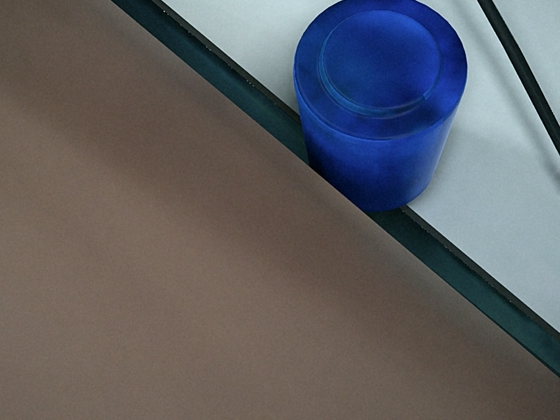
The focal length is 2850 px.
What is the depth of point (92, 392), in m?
0.559
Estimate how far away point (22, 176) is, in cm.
58.2
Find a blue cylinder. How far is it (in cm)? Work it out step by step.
Position in the image: (354, 128)
Opposite edges: (293, 70), (450, 128)
Apparent size = √((450 - 293)² + (128 - 70)²) = 167 px
Actual size ≈ 3.4 cm
Distance = focal length · actual size / apparent size = 2850 · 3.4 / 167 = 58.0 cm
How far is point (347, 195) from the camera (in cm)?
59.5
